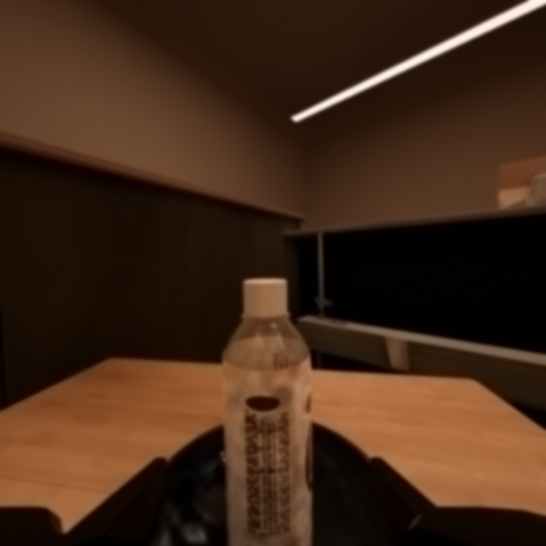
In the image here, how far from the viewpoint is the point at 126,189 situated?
0.647 meters

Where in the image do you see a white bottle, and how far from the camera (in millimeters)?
(281, 507), 147 millimeters

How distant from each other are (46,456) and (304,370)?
360 millimetres

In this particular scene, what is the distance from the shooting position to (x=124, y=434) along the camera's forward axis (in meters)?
0.317

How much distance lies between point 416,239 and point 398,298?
23.6cm

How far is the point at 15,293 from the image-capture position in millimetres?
493

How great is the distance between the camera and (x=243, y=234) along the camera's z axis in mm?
985

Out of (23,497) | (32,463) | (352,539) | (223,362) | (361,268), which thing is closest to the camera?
(223,362)

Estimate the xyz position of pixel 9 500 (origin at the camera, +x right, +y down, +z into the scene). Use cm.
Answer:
(-26.1, 22.5, 23.0)

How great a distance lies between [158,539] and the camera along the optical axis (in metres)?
0.173

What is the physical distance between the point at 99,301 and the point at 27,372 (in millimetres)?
193

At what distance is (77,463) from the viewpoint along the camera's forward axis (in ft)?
0.891

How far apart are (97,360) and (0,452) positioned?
338 mm

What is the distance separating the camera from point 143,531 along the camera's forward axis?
0.269ft

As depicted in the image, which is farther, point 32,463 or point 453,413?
point 453,413

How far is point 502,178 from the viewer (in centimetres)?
72.1

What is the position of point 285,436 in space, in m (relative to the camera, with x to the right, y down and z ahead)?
(0.008, 0.102, 0.145)

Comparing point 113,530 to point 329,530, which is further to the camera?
point 329,530
